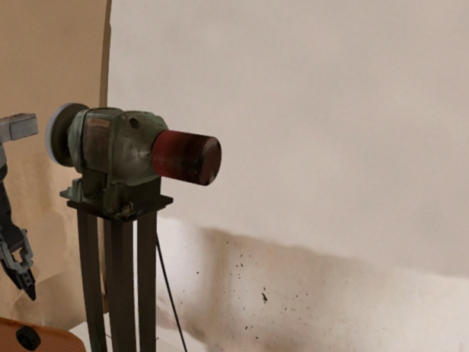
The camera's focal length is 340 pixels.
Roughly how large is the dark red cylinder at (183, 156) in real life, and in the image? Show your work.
True size ≈ 11.4 cm
Opposite edges: (152, 151), (220, 163)
Size in pixels = sqrt((220 - 152)^2 + (163 - 151)^2) = 69 px
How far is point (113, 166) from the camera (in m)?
0.56
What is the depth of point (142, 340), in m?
0.76
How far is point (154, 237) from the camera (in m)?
0.69
